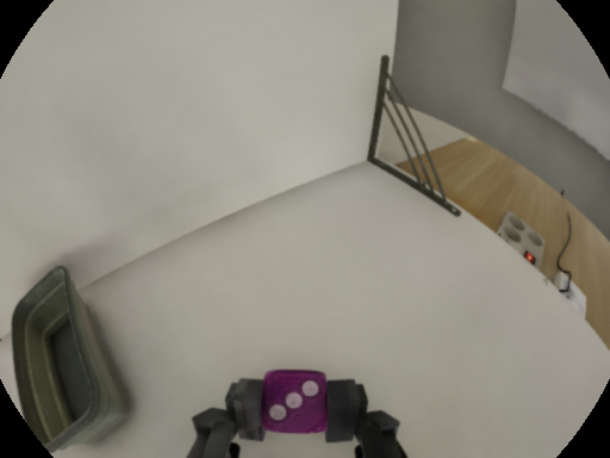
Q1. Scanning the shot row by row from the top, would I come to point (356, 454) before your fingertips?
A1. No.

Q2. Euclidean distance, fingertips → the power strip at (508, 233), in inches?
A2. About 15.7 in from the power strip at (508, 233).

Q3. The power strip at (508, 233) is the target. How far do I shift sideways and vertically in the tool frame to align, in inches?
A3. It's 13.7 in right and 4.1 in up in the gripper's frame.

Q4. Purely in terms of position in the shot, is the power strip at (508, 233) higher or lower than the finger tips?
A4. In the shot, the power strip at (508, 233) appears higher than the finger tips.

